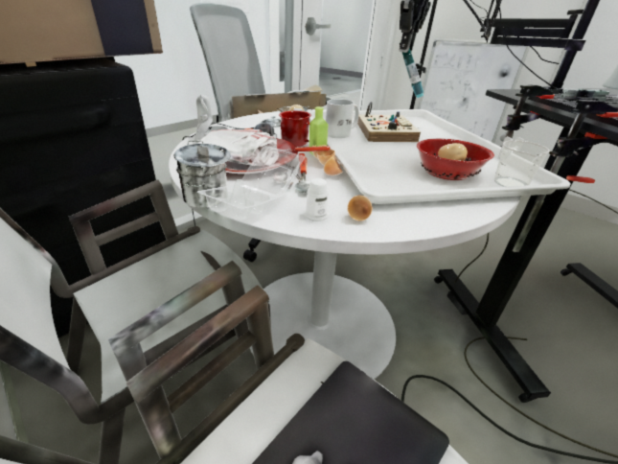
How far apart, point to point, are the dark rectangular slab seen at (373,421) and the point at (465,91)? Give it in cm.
239.7
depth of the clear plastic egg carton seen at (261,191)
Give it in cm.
63.7
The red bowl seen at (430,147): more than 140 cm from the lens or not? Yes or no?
No.
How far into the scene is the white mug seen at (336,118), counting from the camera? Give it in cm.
96.8
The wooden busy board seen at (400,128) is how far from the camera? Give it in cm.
99.7
